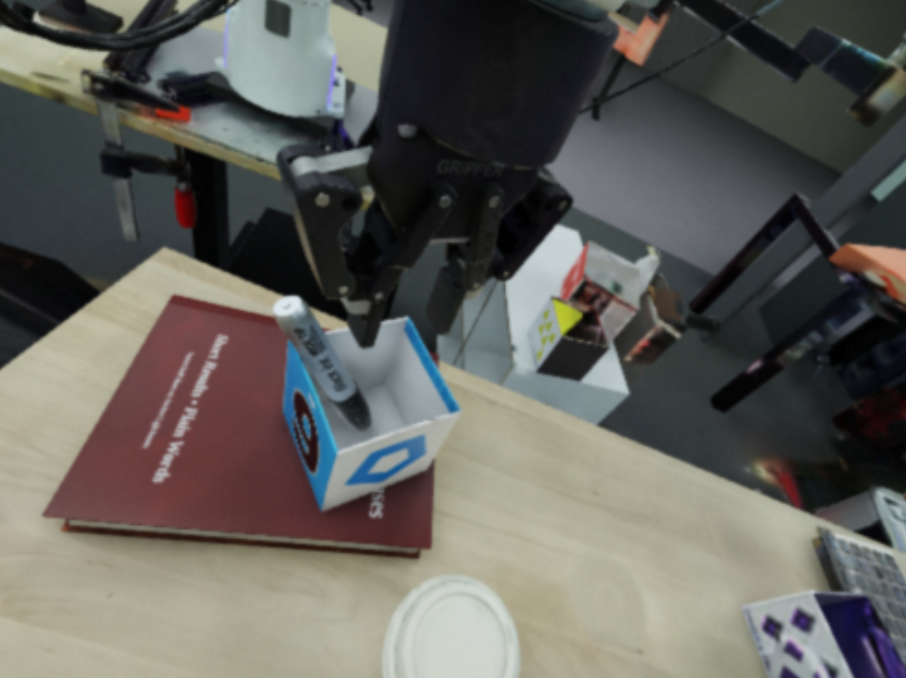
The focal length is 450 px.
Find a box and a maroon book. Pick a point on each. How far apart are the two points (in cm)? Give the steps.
Box: at (585, 355), depth ≈ 91.8 cm
Maroon book: at (157, 465), depth ≈ 30.7 cm
Offset in the image plane ≈ 43.9 cm
Depth offset = 91.8 - 30.7 = 61.1 cm
Straight-line distance = sqrt(offset in the image plane^2 + depth offset^2) = sqrt(43.9^2 + 61.1^2) = 75.2 cm
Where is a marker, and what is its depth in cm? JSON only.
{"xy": [320, 348], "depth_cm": 29.0}
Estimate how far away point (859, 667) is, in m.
0.418
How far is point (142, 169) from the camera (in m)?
0.650
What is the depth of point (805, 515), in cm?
58.1
